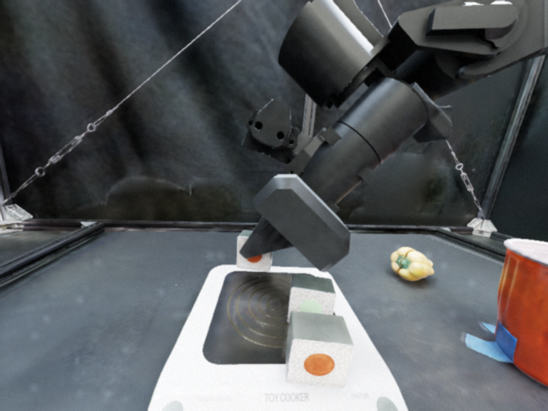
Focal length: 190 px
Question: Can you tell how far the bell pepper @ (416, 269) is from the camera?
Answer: 289 mm

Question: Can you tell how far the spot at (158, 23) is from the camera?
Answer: 362 mm

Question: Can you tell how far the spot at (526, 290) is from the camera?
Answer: 167 mm

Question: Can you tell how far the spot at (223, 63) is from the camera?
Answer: 395 mm

